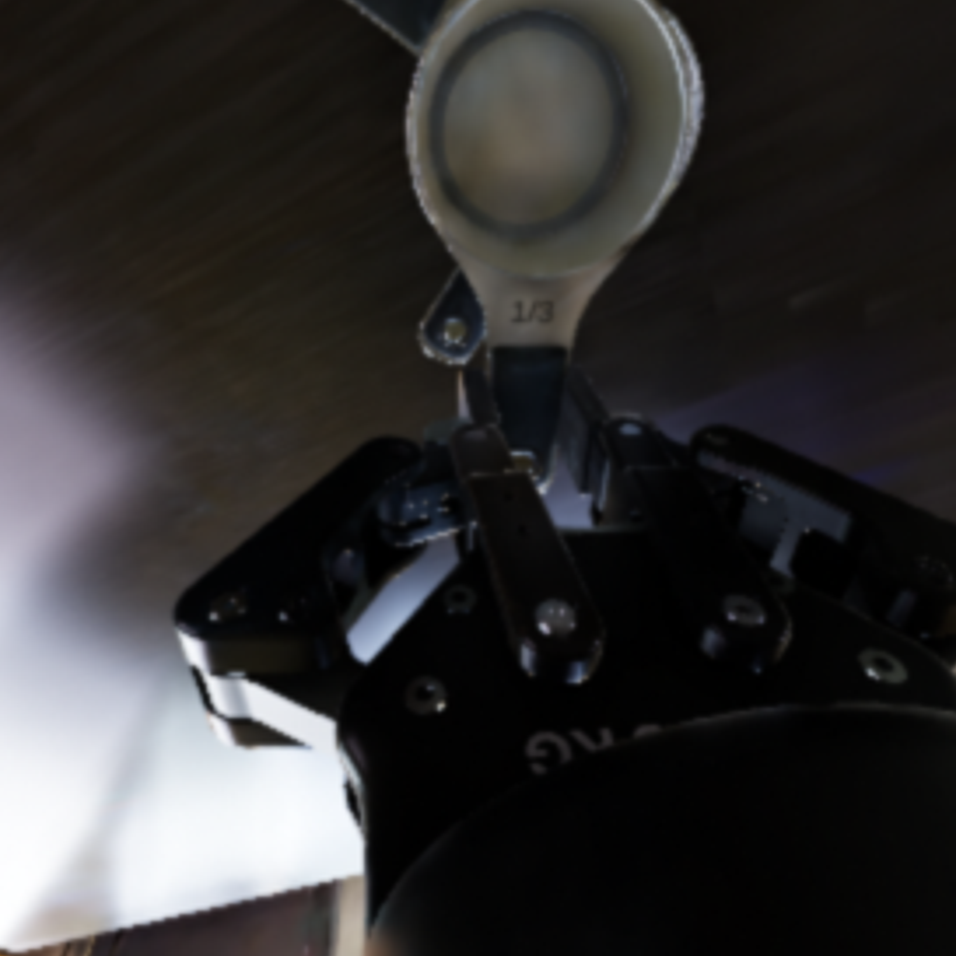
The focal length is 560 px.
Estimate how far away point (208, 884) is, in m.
0.746
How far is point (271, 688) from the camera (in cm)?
7.9
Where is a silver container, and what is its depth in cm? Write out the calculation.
Location: (572, 43)
Opposite edges: (409, 160), (629, 251)
Size in the image = sqrt((629 - 409)**2 + (251 - 160)**2) = 238 px
Real size ~ 5.8 cm
Distance = focal length * real size / size in the image = 560 * 5.8 / 238 = 13.6 cm
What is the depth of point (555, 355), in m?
0.153
